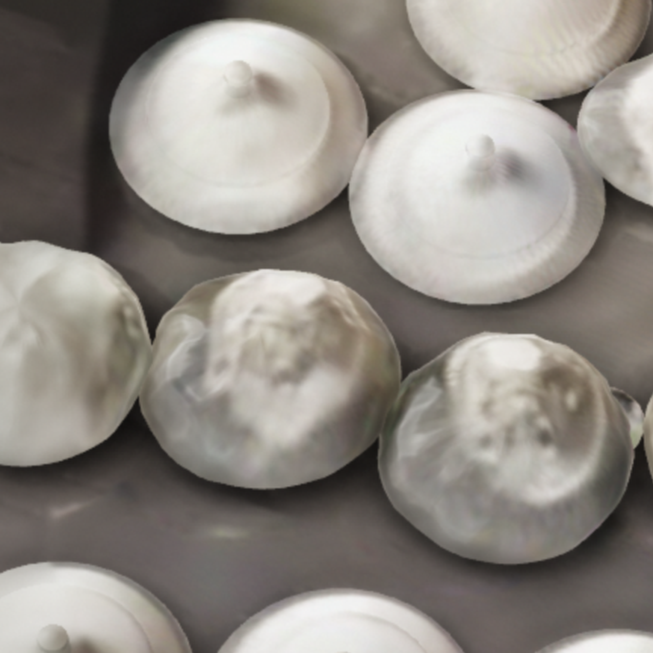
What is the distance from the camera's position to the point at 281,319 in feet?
1.834

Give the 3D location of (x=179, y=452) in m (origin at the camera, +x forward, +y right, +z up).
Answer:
(0.560, -0.017, -0.014)

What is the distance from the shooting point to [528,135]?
22.90 inches

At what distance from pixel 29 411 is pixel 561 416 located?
0.059 metres

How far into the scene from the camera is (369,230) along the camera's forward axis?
579mm

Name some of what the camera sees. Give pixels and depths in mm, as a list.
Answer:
- white lid [487, 189]: 575 mm

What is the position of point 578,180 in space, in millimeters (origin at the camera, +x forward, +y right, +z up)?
(582, 29, 17)

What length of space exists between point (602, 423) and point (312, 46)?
0.065 meters

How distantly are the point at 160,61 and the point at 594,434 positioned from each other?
74 millimetres

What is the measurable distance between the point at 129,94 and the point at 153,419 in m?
0.046

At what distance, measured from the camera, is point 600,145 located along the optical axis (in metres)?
0.581

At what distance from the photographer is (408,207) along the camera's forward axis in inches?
22.73

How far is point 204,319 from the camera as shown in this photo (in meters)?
0.560

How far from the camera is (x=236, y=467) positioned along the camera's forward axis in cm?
55.7

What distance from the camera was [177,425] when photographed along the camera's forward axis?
0.559 m
